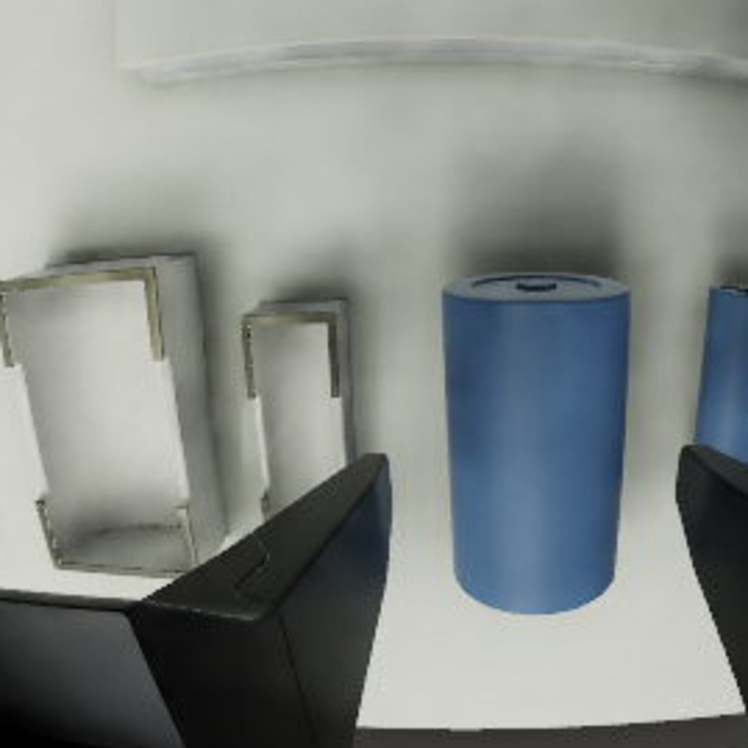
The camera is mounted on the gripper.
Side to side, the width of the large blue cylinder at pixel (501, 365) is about 3 cm.
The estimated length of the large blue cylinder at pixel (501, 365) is 6 cm.
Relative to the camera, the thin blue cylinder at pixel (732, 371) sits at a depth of 12 cm.
